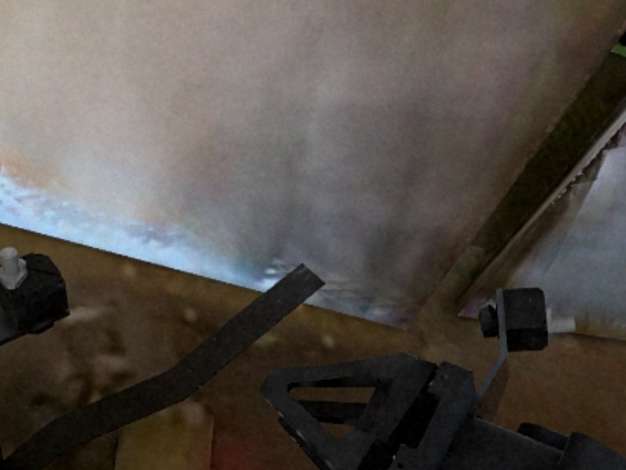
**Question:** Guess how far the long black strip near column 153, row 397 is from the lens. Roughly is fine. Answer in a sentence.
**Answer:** In this image, the depth of the long black strip near column 153, row 397 is roughly 17in.

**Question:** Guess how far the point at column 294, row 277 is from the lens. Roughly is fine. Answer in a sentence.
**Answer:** In this image, the depth of the point at column 294, row 277 is roughly 18in.

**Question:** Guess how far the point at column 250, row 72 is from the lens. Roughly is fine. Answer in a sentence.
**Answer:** In this image, the depth of the point at column 250, row 72 is roughly 19in.

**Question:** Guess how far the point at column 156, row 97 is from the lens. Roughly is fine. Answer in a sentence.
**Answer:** In this image, the depth of the point at column 156, row 97 is roughly 19in.

